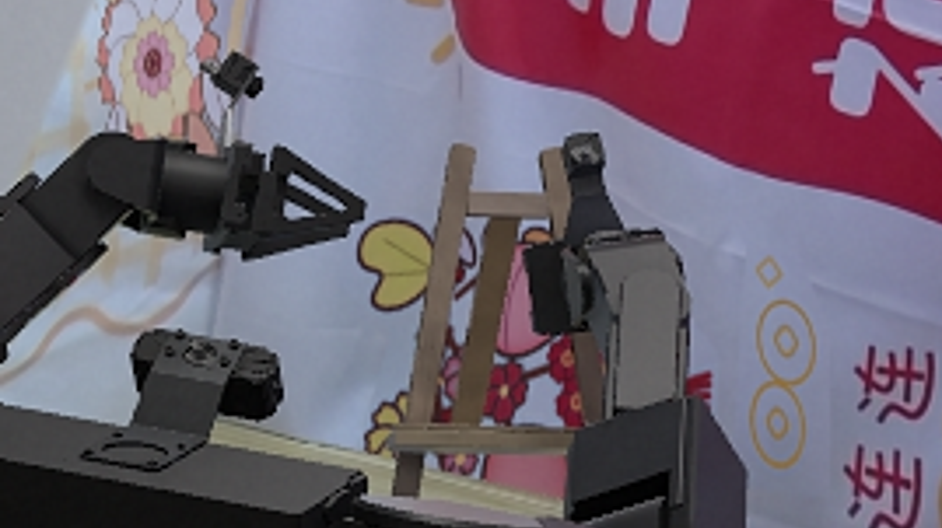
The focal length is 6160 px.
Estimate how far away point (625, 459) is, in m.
4.098
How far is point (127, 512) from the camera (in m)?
3.701
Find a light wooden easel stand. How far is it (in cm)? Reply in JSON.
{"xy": [467, 403], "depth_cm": 457.7}
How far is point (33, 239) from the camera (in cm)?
432.2
